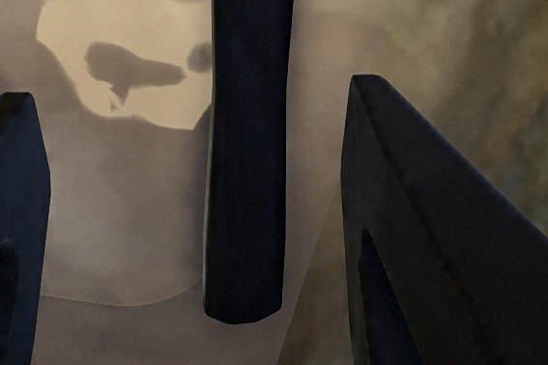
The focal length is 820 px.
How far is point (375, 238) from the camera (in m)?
0.07
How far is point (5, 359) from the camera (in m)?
0.07
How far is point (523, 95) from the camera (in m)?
0.16
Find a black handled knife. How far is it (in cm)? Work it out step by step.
Position in the image: (235, 245)
Edges: (212, 65), (287, 67)
Size in pixels = sqrt((287 - 212)^2 + (67 - 65)^2) = 75 px
Physical size ≈ 1.4 cm
Distance from the camera = focal length * physical size / size in pixels = 820 * 1.4 / 75 = 15.3 cm
